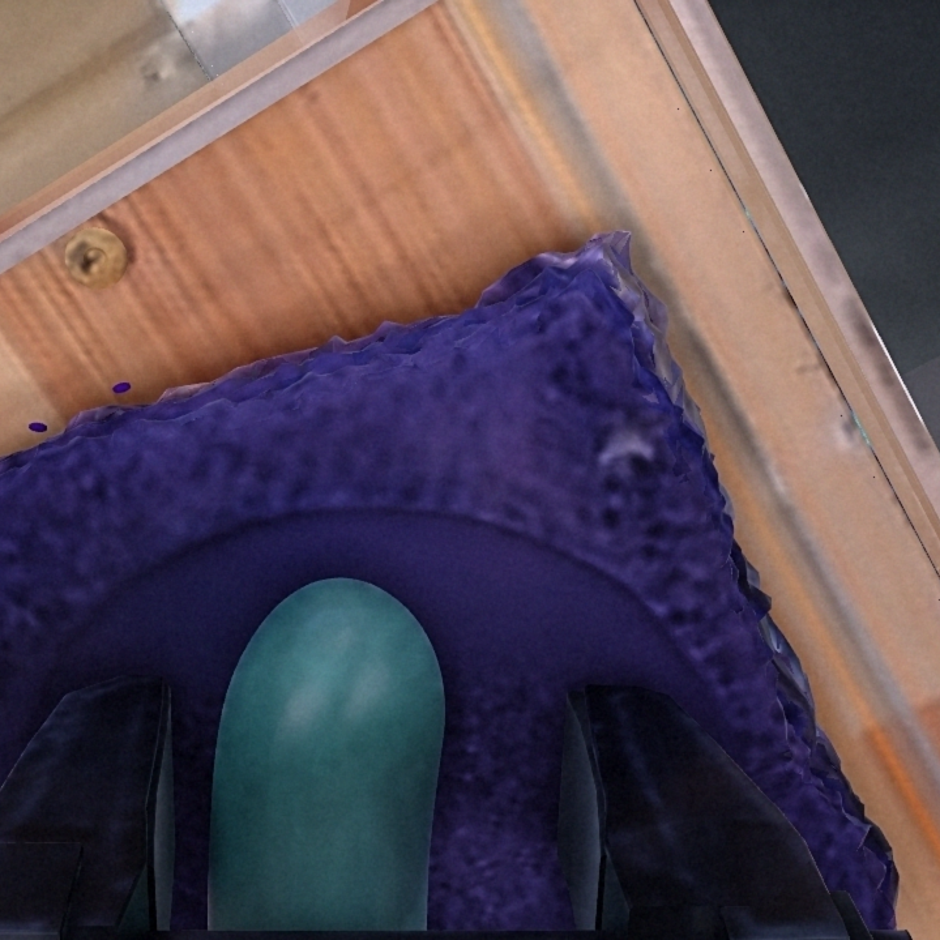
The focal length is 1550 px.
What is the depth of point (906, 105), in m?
0.67
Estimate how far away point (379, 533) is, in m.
0.17
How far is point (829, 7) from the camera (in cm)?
65.6
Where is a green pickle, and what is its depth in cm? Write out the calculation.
Pixel: (313, 846)
Edges: (215, 749), (439, 766)
Size in the image = √((439 - 215)² + (766 - 749)²) = 225 px
Physical size ≈ 2.3 cm
Depth = focal length × physical size / size in the image = 1550 × 2.3 / 225 = 15.8 cm
